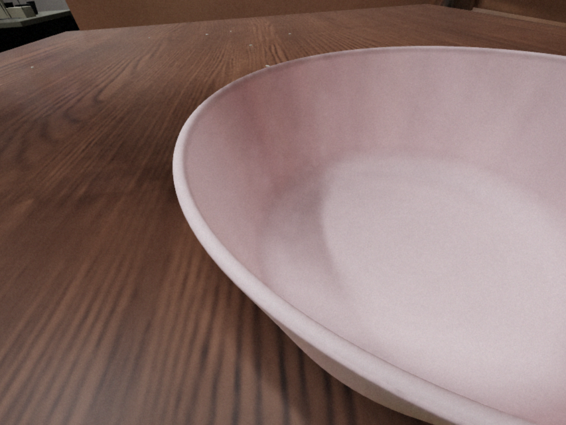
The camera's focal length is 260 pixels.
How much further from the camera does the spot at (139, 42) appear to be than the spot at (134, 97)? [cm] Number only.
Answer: 20.1
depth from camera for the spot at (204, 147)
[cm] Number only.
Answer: 6.2
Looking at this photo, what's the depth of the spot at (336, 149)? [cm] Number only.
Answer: 11.5
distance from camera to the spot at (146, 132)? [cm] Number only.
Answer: 17.5
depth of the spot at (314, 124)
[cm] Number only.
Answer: 10.6
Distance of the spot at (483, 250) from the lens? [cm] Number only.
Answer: 8.3
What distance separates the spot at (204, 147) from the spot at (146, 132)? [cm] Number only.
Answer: 13.8
